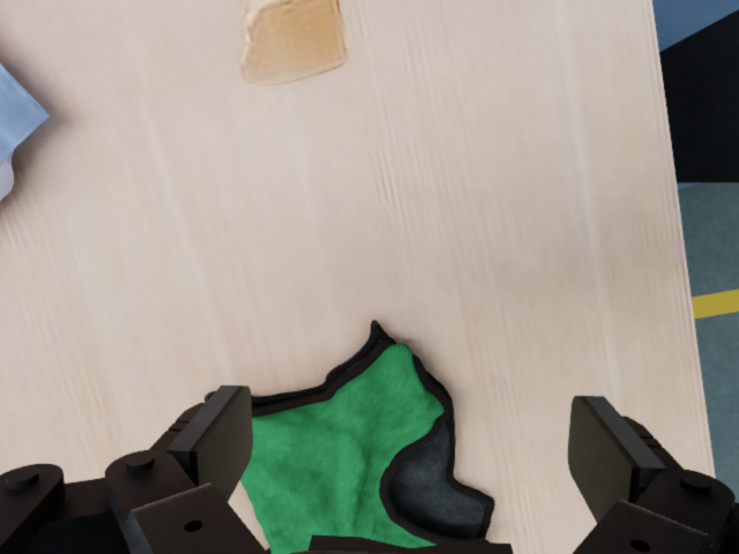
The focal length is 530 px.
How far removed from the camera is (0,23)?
1.245ft

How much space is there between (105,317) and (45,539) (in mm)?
350

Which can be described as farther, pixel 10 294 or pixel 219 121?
pixel 10 294

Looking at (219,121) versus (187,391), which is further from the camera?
(187,391)

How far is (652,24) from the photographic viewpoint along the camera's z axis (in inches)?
13.55

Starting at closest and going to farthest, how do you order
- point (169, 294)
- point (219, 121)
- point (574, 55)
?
point (574, 55) → point (219, 121) → point (169, 294)

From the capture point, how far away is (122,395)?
42.1 cm

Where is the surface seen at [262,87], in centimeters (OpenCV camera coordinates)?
(-7.4, -13.2, 37.2)

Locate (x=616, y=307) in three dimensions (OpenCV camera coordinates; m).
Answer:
(0.175, 0.022, 0.377)

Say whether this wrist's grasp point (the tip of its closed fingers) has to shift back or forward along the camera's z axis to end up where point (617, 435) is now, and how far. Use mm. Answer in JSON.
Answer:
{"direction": "back", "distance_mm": 35}

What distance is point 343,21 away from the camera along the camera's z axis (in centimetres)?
36.0

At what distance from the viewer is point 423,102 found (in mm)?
364

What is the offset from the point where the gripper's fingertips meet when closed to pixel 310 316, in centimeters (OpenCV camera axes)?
(-5.5, -0.9, 24.8)

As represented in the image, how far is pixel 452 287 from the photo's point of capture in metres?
0.385

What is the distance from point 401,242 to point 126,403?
0.819 feet

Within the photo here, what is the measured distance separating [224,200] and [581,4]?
27.5 centimetres

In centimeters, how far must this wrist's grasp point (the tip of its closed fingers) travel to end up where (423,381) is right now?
23.4

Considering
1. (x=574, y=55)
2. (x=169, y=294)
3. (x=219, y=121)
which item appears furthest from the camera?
(x=169, y=294)

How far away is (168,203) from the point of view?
0.392 meters

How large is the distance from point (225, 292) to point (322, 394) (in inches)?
4.10

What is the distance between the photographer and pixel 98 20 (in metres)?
0.373

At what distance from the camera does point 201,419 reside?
121 mm

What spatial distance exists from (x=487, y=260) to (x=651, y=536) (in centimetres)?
31.2

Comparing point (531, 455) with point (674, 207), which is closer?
point (674, 207)

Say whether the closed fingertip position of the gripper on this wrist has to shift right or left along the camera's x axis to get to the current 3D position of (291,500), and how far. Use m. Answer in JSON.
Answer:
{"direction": "left", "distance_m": 0.068}

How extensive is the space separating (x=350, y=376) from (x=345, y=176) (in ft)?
0.469

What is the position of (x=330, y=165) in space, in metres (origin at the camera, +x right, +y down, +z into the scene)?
(-0.027, -0.079, 0.377)
